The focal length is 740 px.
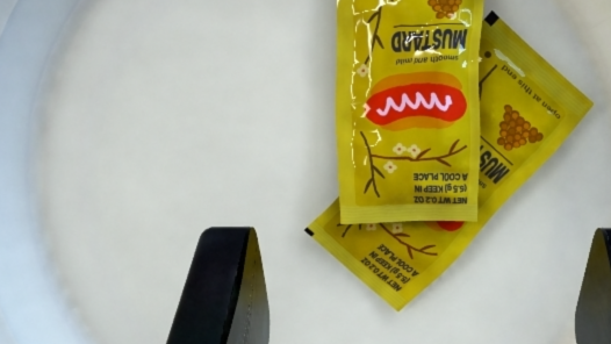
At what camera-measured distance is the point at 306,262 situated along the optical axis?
0.214 meters

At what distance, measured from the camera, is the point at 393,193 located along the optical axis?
19.8cm

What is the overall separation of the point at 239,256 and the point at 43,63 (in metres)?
0.140

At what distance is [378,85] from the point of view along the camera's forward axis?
0.196 m

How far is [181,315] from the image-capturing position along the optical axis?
3.43 inches

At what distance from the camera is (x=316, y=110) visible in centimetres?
20.8

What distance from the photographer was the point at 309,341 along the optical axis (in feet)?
0.713

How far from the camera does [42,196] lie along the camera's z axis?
0.221 metres

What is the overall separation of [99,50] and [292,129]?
0.057 m

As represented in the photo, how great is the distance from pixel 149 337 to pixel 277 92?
0.082m

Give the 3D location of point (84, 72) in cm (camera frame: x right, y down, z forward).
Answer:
(-6.1, -2.7, 21.5)

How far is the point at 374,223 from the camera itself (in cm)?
20.5

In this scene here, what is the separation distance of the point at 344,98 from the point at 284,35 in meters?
0.024

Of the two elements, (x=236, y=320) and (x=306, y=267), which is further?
(x=306, y=267)

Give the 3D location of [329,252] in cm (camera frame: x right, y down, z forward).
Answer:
(0.7, 2.3, 21.3)

